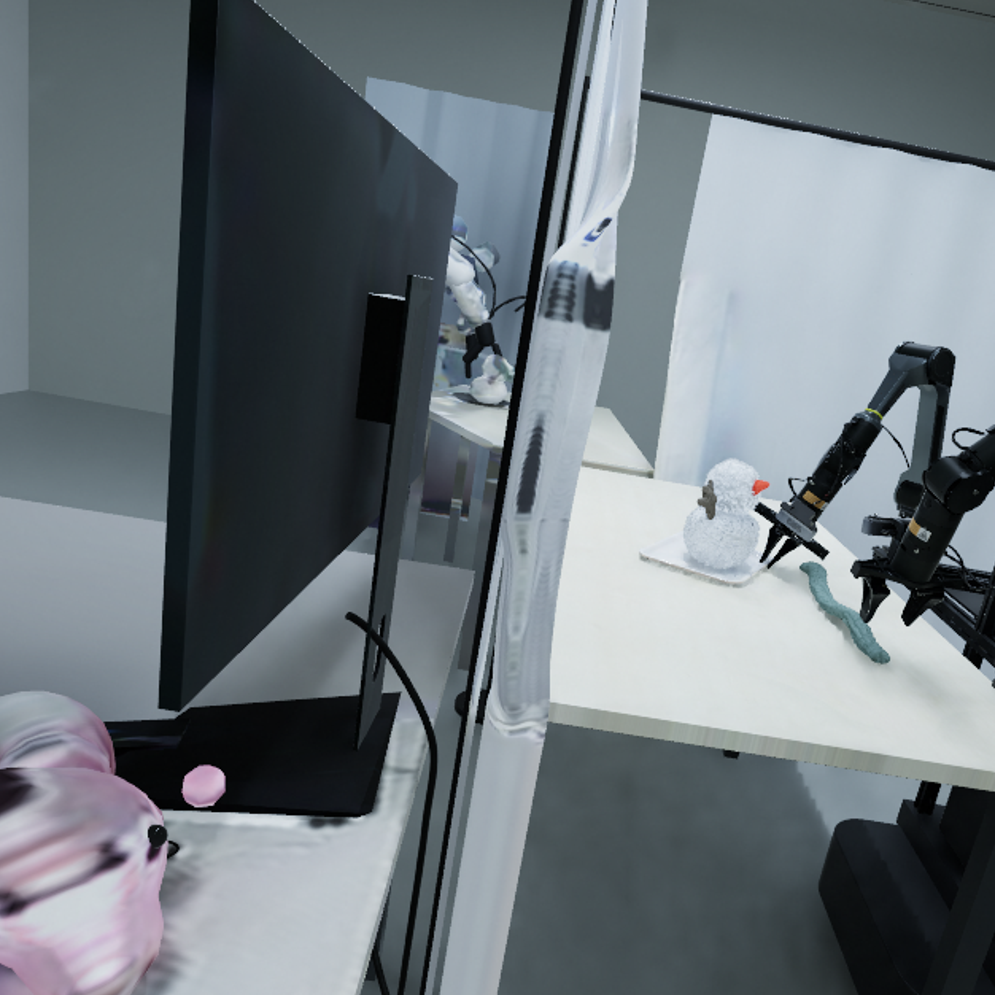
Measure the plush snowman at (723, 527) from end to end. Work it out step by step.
Physical size ≈ 19.8 cm
Opposite edges: (706, 565), (753, 467)
Size in the image = √((753 − 706)² + (565 − 467)²) = 109 px
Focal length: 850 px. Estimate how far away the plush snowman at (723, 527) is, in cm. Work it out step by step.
Depth = focal length × physical size / size in the image = 850 × 19.8 / 109 = 154.4 cm
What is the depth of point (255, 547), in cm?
51.4
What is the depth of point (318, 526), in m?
0.644
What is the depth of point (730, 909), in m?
1.788
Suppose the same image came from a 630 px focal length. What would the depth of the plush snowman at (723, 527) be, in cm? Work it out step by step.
Depth = focal length × physical size / size in the image = 630 × 19.8 / 109 = 114.4 cm
